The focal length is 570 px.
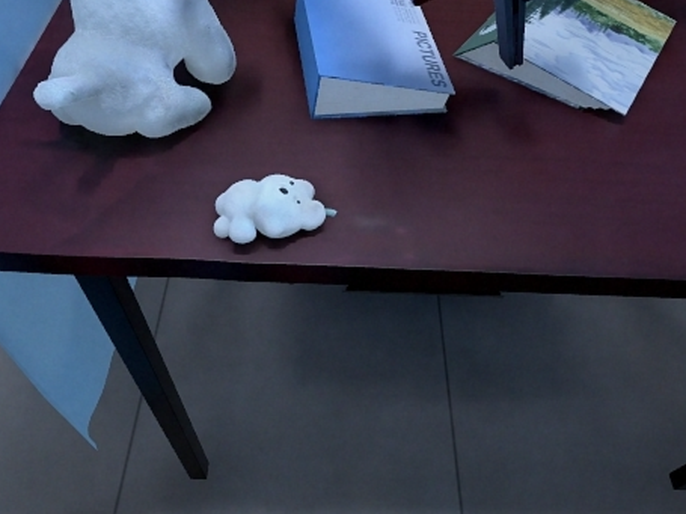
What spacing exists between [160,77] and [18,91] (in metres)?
0.16

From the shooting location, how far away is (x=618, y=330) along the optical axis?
1.25m

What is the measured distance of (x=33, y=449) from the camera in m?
1.03

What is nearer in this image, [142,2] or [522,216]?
[142,2]

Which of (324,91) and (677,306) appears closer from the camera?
(324,91)

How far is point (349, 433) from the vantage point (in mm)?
1084

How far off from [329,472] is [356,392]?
16.2 centimetres

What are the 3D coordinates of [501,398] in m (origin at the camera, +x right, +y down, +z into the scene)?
(0.315, 0.282, 1.142)

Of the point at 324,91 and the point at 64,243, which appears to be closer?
the point at 64,243

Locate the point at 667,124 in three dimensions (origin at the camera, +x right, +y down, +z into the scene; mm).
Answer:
(292, -120, 516)

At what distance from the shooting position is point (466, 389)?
114.9cm

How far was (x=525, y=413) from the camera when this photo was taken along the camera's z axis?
112.6 cm

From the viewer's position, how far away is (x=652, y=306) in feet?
4.24

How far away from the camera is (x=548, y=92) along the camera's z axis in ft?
1.74

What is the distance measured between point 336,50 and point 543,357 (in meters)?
0.92

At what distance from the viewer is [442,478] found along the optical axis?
104.4 cm

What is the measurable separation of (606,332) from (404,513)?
0.60 meters
